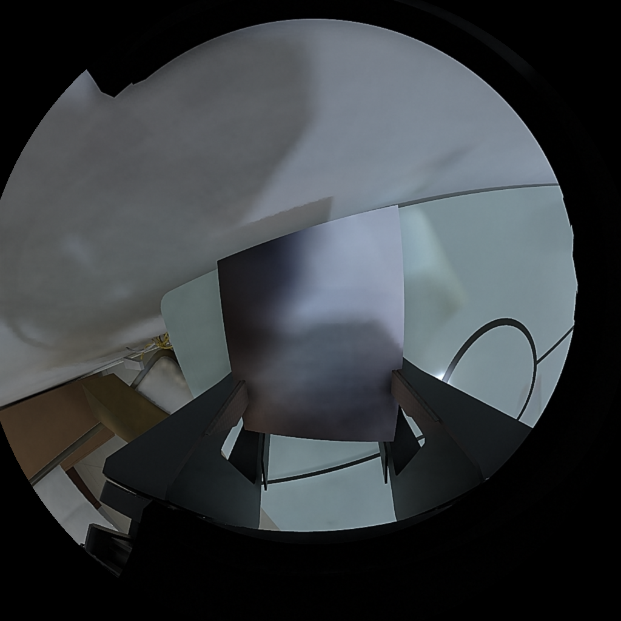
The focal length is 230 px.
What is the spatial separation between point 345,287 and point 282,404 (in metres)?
0.043

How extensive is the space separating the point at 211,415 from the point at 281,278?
0.044 meters

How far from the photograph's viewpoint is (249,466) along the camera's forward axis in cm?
7.3

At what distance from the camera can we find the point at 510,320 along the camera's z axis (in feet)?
0.405

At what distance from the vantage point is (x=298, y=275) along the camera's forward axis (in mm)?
67

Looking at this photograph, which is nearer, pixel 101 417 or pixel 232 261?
pixel 232 261

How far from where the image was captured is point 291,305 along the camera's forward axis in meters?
0.068

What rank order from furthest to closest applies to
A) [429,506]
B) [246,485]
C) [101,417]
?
[101,417] → [246,485] → [429,506]

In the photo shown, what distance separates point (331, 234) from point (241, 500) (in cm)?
9.1

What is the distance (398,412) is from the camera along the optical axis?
0.083 meters

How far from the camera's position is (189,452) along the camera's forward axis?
0.037 m

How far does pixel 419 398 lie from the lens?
5.2 cm

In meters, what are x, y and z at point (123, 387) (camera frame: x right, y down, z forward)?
(-0.467, 0.191, 0.408)

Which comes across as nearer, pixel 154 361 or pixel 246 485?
pixel 246 485

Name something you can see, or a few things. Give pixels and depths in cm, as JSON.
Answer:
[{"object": "small box", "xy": [305, 378], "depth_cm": 7.0}]

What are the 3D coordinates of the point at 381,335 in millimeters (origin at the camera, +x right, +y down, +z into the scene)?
(22, 8, 69)

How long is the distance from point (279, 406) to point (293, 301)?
36mm

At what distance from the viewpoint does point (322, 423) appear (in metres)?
0.072
